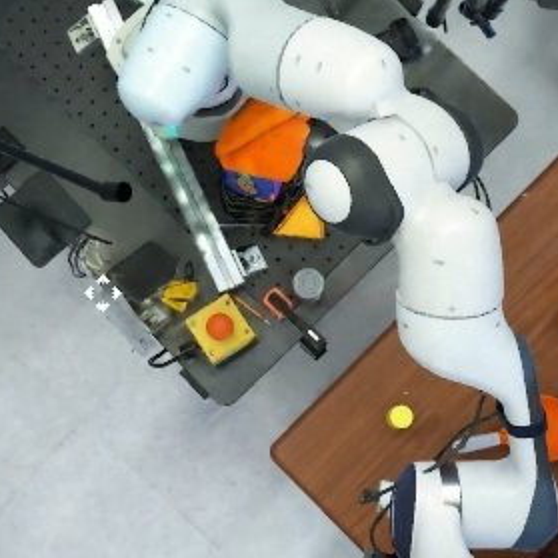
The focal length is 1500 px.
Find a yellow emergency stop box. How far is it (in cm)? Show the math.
Pixel: (215, 341)
Opposite edges: (182, 355), (241, 315)
Apparent size = √((241 − 182)² + (355 − 315)²) = 71 px
Actual size ≈ 10.2 cm
Depth = focal length × actual size ÷ apparent size = 1500 × 10.2 ÷ 71 = 215.5 cm
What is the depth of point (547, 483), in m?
1.634
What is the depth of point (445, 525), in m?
1.628
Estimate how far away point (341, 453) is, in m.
2.052
